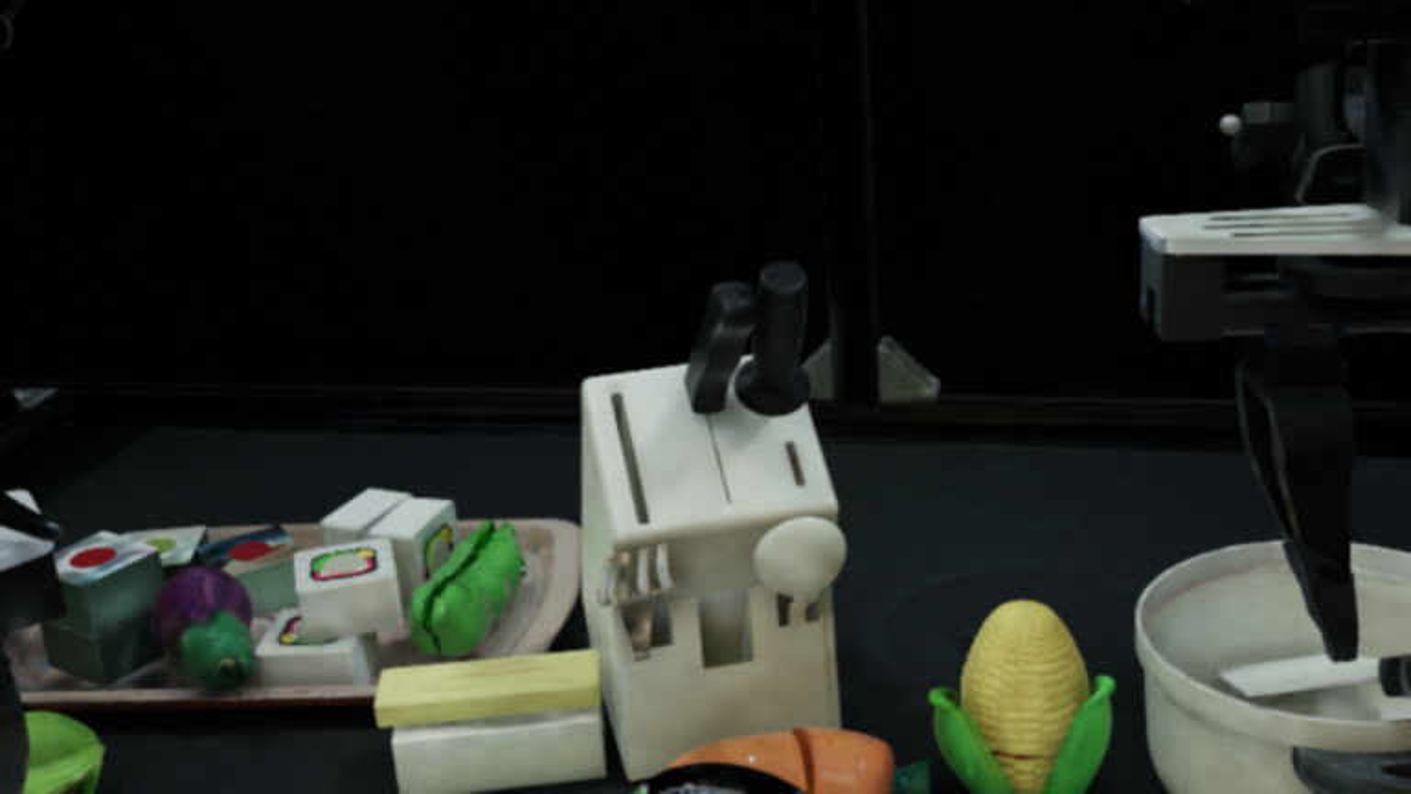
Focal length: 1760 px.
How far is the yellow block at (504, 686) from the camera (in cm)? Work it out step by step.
True size ≈ 7.6 cm
Edge pixels: (375, 699), (600, 677)
Size in pixels = sqrt((600 - 375)^2 + (699 - 677)^2) = 226 px
Distance = focal length * true size / size in pixels = 1760 * 7.6 / 226 = 59.2 cm
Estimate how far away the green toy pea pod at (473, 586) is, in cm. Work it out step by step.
True size ≈ 2.3 cm
Edge pixels: (457, 572), (502, 611)
Size in pixels = sqrt((502 - 457)^2 + (611 - 572)^2) = 60 px
Distance = focal length * true size / size in pixels = 1760 * 2.3 / 60 = 67.5 cm
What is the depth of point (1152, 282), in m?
0.456
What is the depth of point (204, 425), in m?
0.941
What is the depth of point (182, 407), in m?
0.940
